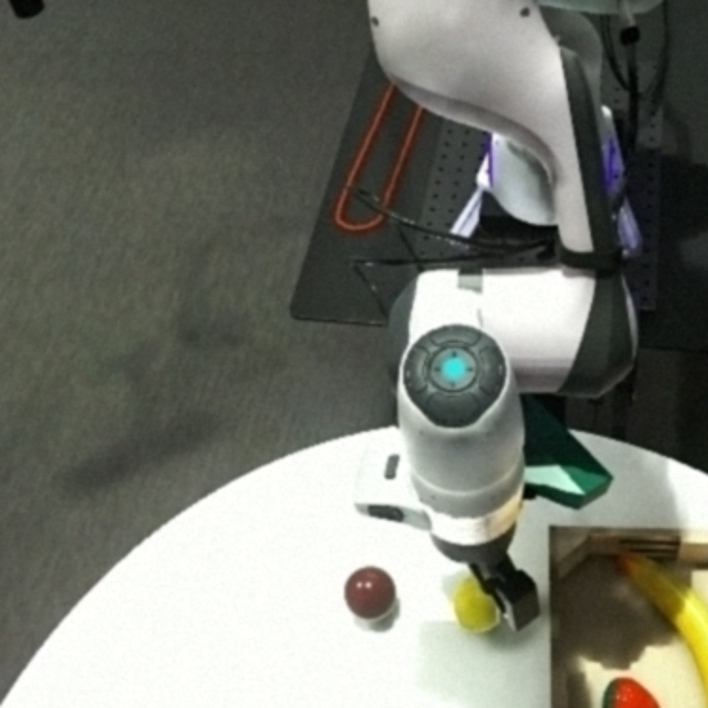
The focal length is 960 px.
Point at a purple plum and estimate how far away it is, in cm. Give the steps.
Location: (373, 602)
Opposite edges: (371, 566), (371, 620)
Span in pixels = 620 - 566 = 54 px
Physical span ≈ 5.1 cm
Depth = focal length × physical span / span in pixels = 960 × 5.1 / 54 = 90.7 cm
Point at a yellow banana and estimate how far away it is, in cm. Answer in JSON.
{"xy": [699, 633], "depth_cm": 88.6}
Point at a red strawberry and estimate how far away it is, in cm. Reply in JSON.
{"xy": [637, 703], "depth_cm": 85.0}
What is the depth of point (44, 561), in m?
1.91
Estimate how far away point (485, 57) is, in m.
0.60
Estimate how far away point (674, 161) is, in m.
1.29
